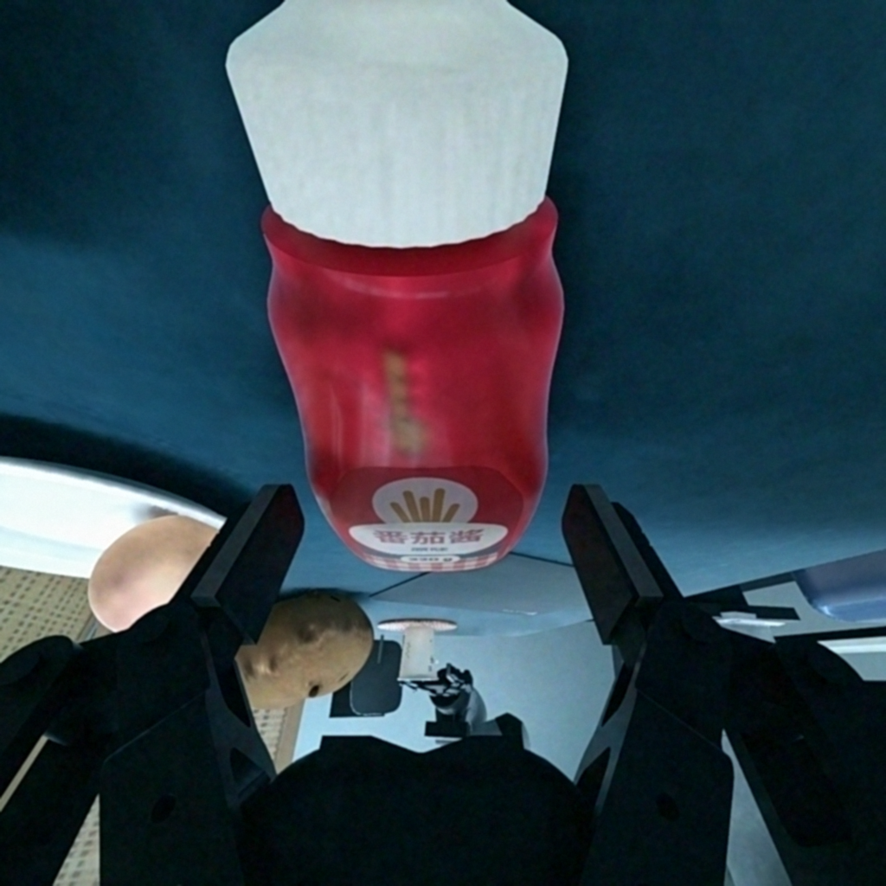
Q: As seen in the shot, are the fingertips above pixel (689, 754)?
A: Yes.
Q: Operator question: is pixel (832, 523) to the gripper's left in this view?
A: no
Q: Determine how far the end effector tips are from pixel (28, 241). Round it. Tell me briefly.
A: Around 12 centimetres, I'd say.
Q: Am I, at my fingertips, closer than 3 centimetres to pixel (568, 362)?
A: no
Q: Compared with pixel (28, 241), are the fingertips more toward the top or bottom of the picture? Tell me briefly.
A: The fingertips are nearer the bottom of the picture than pixel (28, 241).
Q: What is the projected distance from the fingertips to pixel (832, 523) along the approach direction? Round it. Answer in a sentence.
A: I'd say 7 centimetres.
